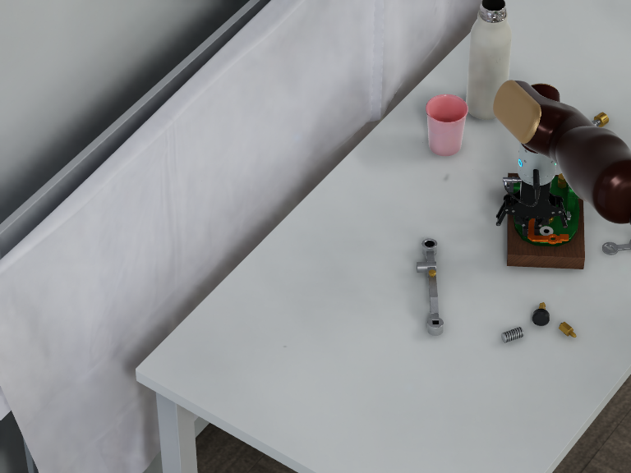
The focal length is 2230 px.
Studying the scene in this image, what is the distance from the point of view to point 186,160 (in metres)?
3.314

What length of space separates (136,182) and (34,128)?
242 millimetres

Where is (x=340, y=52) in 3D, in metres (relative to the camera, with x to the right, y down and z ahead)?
(0.040, -0.295, 3.593)

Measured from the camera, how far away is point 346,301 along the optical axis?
11.129ft

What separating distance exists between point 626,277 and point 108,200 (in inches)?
32.22

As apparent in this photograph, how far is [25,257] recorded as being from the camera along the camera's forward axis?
3065 mm

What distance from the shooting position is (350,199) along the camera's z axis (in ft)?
11.617

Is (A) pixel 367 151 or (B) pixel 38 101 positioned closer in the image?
(B) pixel 38 101

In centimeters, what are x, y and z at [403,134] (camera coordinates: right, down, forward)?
(14.3, -16.7, 364.3)

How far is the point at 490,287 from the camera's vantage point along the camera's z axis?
341.1cm

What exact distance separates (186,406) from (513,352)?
1.614 ft

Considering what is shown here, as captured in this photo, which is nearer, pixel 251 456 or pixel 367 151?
pixel 367 151

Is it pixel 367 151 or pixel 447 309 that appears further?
pixel 367 151

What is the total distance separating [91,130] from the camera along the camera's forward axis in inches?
138.22

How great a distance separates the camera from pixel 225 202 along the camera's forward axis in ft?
11.412

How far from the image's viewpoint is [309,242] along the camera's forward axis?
3477 millimetres

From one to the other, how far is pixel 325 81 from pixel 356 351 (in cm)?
50.1
